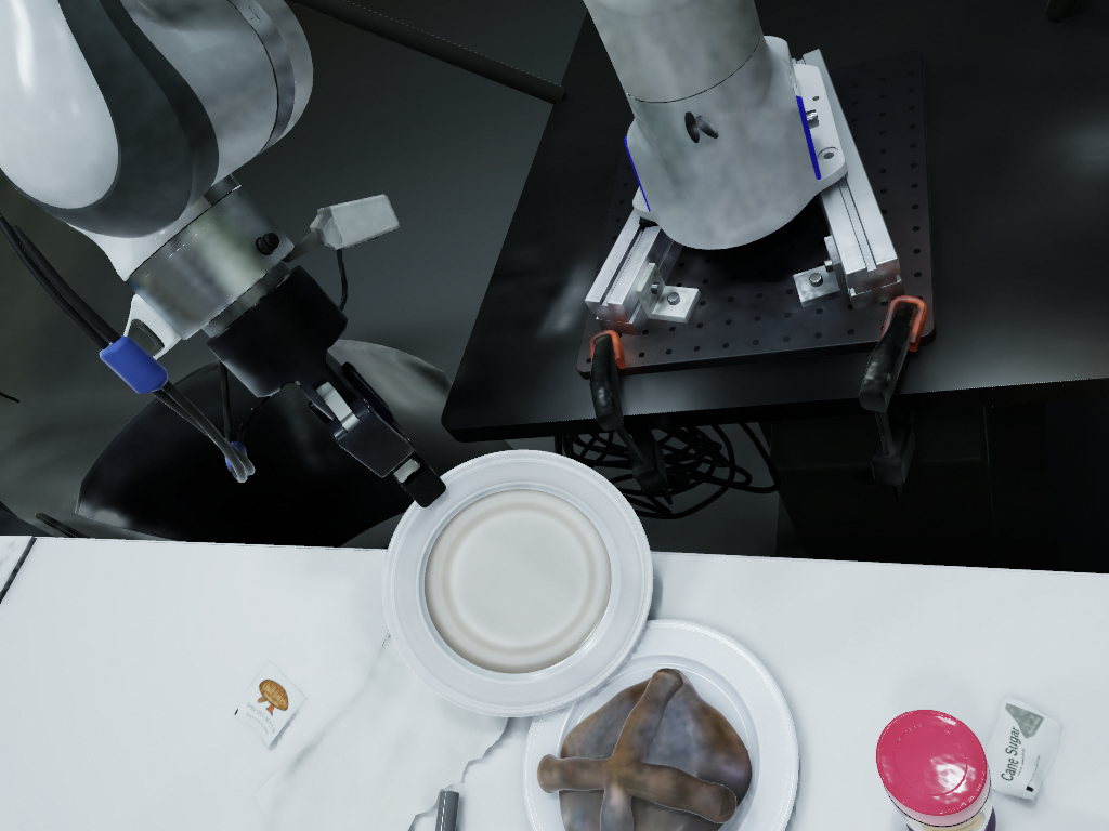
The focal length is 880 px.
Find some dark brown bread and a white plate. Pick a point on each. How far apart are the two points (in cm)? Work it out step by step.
Dark brown bread: at (685, 765), depth: about 55.5 cm
White plate: at (474, 607), depth: about 62.3 cm
Difference across the image: about 16.2 cm
Depth difference = 62.3 - 55.5 = 6.8 cm
Straight-line distance = sqrt(difference across the image^2 + depth difference^2) = sqrt(16.2^2 + 6.8^2) = 17.6 cm
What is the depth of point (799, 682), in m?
0.59
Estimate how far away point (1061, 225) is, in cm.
69.3
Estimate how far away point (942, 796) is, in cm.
40.9
